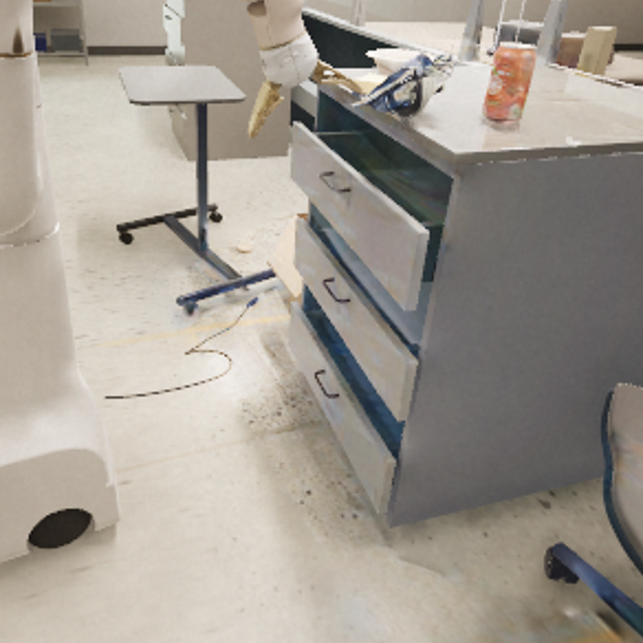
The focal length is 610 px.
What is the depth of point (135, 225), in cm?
245.7
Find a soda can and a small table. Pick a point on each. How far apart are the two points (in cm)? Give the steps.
Soda can: at (500, 106), depth ≈ 99.2 cm
Small table: at (183, 84), depth ≈ 210.3 cm
Difference in the image plane ≈ 78.5 cm
Depth difference = 210.3 - 99.2 = 111.1 cm
Total distance = √(difference in the image plane² + depth difference²) = √(78.5² + 111.1²) = 136.0 cm
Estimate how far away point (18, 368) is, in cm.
111.6
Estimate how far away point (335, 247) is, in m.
1.555
